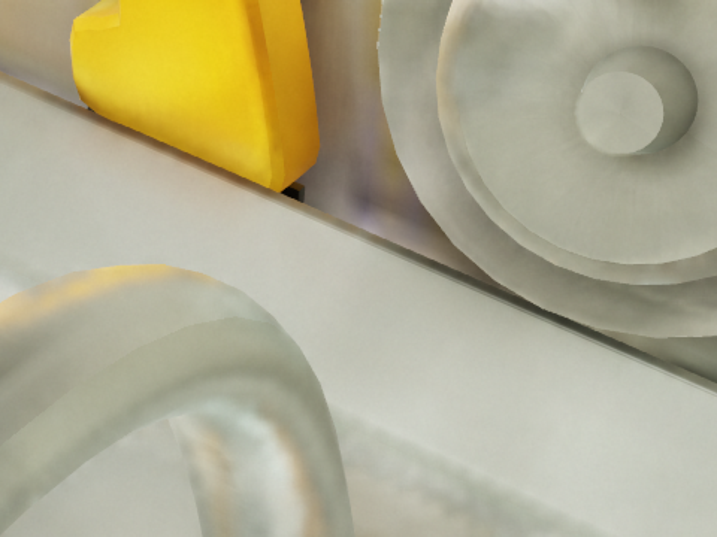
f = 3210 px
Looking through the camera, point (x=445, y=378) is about 19.0 inches away.
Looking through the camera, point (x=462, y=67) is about 18.0 inches away.
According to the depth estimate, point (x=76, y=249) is 20.1 inches from the camera.
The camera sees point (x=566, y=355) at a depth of 18.8 inches.
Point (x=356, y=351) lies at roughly 19.2 inches from the camera.
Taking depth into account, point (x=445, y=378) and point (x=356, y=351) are 0.6 inches apart.
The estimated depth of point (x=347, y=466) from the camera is 19.2 inches.
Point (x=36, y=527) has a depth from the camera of 21.2 inches.
